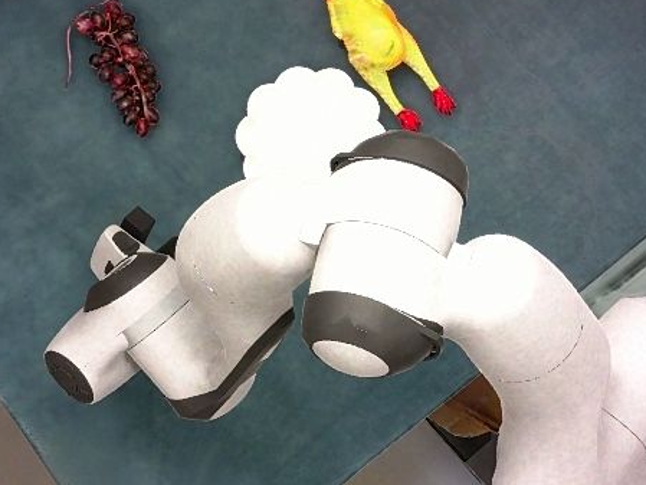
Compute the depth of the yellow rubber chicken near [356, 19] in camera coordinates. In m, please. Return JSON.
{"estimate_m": 2.32}
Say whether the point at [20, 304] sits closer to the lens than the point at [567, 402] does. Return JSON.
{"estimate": false}
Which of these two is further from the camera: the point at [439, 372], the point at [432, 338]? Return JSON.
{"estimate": "point at [439, 372]"}
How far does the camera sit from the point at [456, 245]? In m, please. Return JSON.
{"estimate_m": 1.72}
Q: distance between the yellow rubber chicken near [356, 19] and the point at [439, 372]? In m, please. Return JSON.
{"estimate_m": 0.41}
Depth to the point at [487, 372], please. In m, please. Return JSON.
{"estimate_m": 1.77}
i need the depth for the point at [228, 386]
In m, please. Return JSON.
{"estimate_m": 1.98}
